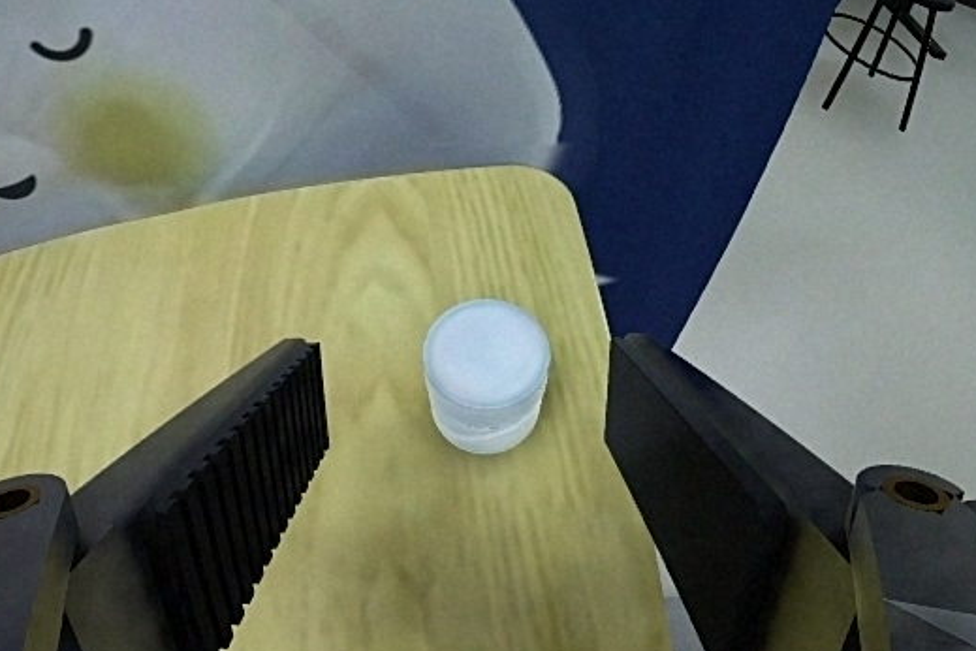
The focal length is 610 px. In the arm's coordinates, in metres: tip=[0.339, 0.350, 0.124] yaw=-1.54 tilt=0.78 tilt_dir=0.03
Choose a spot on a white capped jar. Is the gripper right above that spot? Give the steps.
White capped jar: pixel (454, 433)
Where the gripper would land: (470, 491)
Error right in the picture ≈ -0.004 m
Error up in the picture ≈ 0.014 m
Picture right, in the arm's axes = (cos(yaw), sin(yaw)) = (cos(-1.54), sin(-1.54)) = (0.031, -1.000)
Picture up, in the arm's axes = (-sin(yaw), cos(yaw)) = (1.000, 0.031)
Move = error right × picture right + error up × picture up = -0.004 × (0.031, -1.000) + 0.014 × (1.000, 0.031) = (0.014, 0.004) m
Target = tip + move = (0.339, 0.350) + (0.014, 0.004) = (0.353, 0.354) m
Length of the move = √(0.014² + 0.004²) = 0.015 m
Lined up (within 0.02 m)? 0.015 < 0.02, so yes
